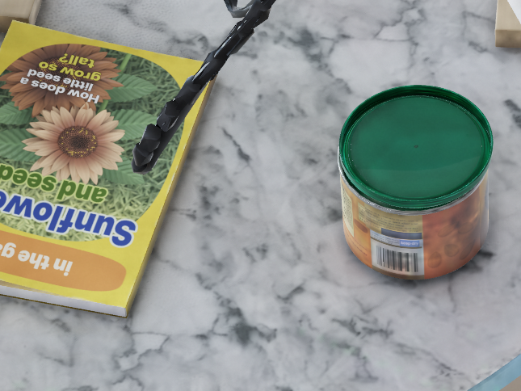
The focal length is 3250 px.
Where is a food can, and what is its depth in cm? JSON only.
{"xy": [434, 165], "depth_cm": 181.2}
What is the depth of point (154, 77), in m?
1.940
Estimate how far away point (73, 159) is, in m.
1.900
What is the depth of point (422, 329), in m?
1.824
